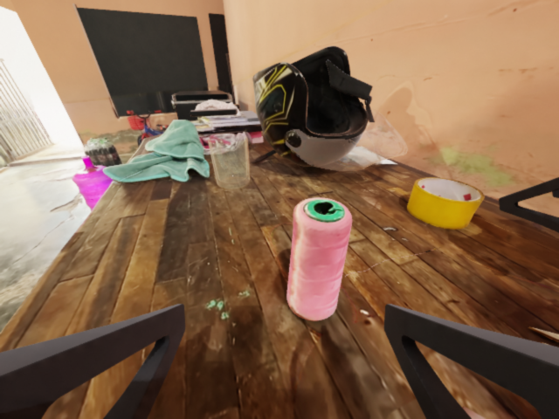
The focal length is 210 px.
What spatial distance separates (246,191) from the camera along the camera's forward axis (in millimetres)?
440

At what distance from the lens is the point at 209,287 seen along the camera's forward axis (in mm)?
236

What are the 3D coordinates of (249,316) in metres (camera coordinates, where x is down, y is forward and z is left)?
(0.106, 0.207, 0.030)

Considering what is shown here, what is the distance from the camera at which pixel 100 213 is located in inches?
14.69

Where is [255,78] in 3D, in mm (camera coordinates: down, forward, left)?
(-270, 431, 50)

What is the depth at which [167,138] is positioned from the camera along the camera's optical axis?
585 mm

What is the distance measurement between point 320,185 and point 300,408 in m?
0.38

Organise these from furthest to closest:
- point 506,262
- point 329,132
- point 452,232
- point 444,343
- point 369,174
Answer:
1. point 329,132
2. point 369,174
3. point 452,232
4. point 506,262
5. point 444,343

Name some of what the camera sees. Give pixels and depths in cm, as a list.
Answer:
- black helmet (338, 128): 54.2 cm
- clear cup (229, 157): 40.7 cm
- teal towel (162, 162): 51.6 cm
- yellow tape roll (444, 209): 31.0 cm
- grey book (245, 117): 70.1 cm
- pink thread spool (317, 298): 17.9 cm

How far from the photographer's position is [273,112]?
399mm

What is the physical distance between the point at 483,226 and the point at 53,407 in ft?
1.73

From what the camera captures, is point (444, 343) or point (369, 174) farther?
point (369, 174)

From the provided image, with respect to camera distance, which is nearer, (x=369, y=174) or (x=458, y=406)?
(x=458, y=406)

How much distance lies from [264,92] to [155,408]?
44.8 centimetres

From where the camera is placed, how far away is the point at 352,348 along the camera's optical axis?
0.594ft

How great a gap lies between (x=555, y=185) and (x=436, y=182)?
0.18 meters

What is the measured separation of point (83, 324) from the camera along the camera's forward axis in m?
0.20

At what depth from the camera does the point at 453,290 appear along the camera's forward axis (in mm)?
230
